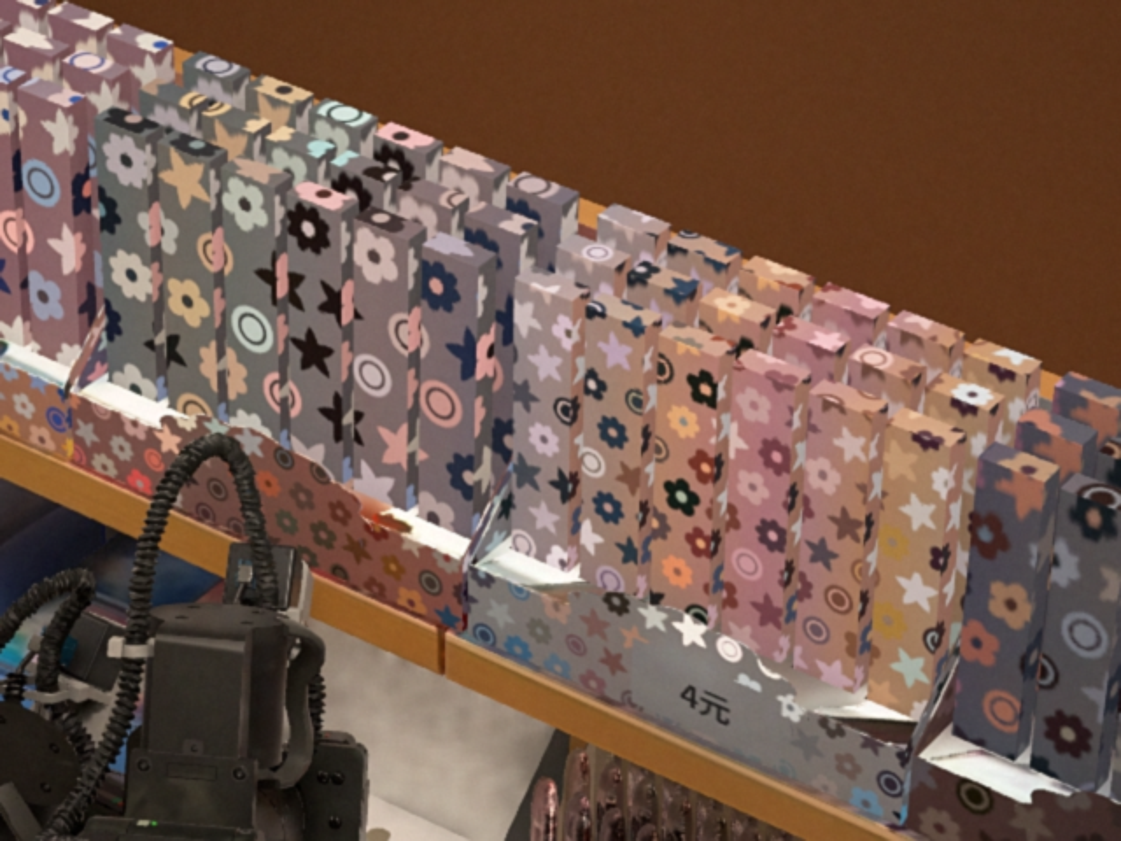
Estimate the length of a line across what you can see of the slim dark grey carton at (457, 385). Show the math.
Physical size: about 3.1 cm
Edges: (420, 384), (491, 386)
Apparent size = sqrt((491 - 420)^2 + (386 - 384)^2) = 71 px
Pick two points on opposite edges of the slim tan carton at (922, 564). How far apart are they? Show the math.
Physical size: about 3.2 cm
Edges: (875, 561), (956, 567)
Apparent size = sqrt((956 - 875)^2 + (567 - 561)^2) = 81 px
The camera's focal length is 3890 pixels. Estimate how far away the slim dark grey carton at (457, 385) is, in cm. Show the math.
Depth = focal length * physical size / apparent size = 3890 * 3.1 / 71 = 169.8 cm
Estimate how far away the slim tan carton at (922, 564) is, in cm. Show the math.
Depth = focal length * physical size / apparent size = 3890 * 3.2 / 81 = 153.7 cm
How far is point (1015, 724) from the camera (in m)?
1.530
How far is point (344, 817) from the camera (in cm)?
164.1
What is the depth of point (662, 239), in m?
1.612
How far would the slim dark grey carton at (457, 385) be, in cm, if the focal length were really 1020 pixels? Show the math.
Depth = focal length * physical size / apparent size = 1020 * 3.1 / 71 = 44.5 cm
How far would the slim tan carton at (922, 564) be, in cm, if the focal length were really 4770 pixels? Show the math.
Depth = focal length * physical size / apparent size = 4770 * 3.2 / 81 = 188.4 cm
